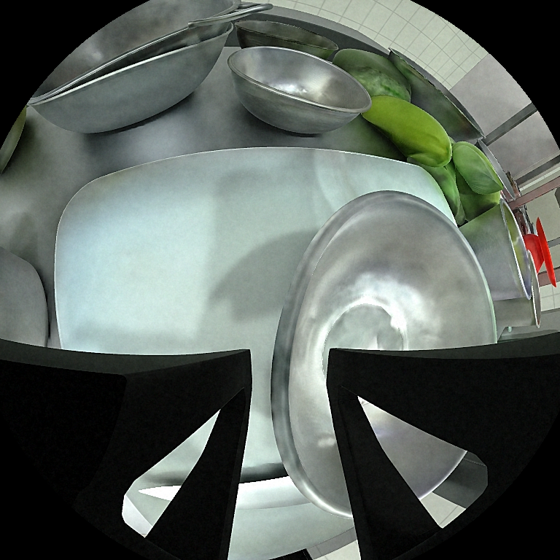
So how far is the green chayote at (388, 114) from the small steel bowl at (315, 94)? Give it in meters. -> ~0.105 m
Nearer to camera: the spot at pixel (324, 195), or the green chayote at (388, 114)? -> the spot at pixel (324, 195)
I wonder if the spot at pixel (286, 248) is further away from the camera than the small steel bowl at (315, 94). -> no
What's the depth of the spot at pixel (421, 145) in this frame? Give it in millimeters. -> ~197 mm
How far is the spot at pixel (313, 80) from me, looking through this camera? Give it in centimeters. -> ~18.9 cm
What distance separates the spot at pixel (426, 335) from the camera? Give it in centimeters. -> ~13.1 cm
